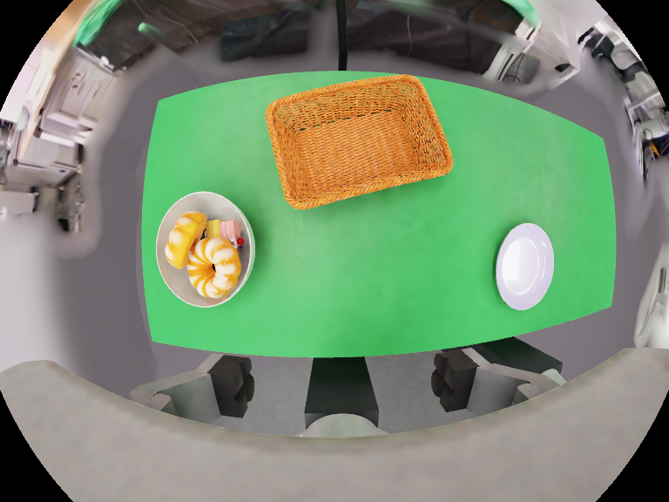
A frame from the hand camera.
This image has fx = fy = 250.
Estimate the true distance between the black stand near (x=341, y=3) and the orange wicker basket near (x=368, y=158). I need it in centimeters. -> roughly 41.5 centimeters
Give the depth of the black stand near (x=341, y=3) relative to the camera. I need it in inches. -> roughly 15.0 inches
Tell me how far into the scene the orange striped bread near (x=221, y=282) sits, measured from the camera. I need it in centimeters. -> roughly 38.1 centimeters
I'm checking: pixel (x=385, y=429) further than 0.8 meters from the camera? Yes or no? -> yes
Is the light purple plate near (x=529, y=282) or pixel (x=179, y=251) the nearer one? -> pixel (x=179, y=251)
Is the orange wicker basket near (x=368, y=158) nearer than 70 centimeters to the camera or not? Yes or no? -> yes
